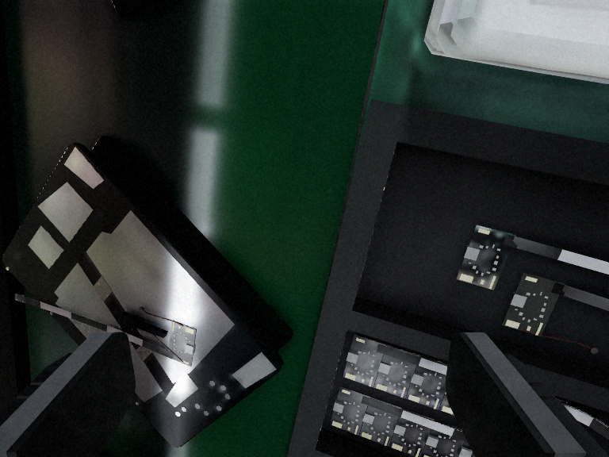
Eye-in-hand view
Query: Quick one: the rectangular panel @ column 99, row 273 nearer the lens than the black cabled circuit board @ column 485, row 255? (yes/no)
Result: No
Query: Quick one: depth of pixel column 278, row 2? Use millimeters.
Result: Approx. 240mm
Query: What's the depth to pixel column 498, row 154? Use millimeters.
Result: Approx. 181mm
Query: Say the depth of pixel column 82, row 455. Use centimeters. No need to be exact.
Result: Approx. 8cm
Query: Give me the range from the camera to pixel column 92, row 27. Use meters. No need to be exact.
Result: Approx. 0.28m
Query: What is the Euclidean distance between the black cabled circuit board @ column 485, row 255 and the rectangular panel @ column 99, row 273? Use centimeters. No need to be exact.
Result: Approx. 29cm
